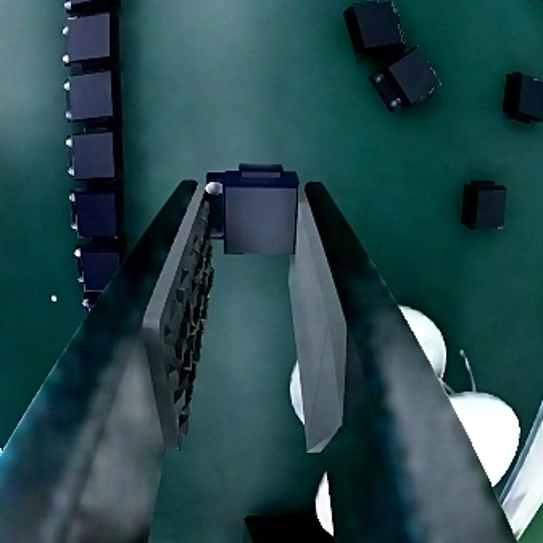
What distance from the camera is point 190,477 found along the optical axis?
0.182 metres

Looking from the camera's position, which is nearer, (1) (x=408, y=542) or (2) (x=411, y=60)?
(1) (x=408, y=542)

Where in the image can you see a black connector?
(371, 23)

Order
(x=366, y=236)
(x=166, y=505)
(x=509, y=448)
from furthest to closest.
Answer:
(x=166, y=505) > (x=366, y=236) > (x=509, y=448)

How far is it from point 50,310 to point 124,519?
0.428 feet

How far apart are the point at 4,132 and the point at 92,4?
0.056 metres

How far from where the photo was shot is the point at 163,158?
0.421 feet

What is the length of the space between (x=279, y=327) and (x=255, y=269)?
2.6 cm

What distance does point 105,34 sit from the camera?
102 millimetres

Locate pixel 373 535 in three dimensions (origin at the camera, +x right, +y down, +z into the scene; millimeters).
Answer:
(9, 23, 30)

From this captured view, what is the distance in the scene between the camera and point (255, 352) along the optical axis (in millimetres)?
158

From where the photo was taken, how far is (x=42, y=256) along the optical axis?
0.444 ft

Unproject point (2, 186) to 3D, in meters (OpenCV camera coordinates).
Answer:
(-0.098, -0.030, 0.124)

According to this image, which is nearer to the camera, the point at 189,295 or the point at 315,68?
the point at 189,295

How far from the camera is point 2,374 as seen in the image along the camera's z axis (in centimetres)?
15.2

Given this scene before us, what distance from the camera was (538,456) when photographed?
207 mm

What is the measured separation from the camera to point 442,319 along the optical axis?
16.3 centimetres

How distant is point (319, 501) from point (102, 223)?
0.109m
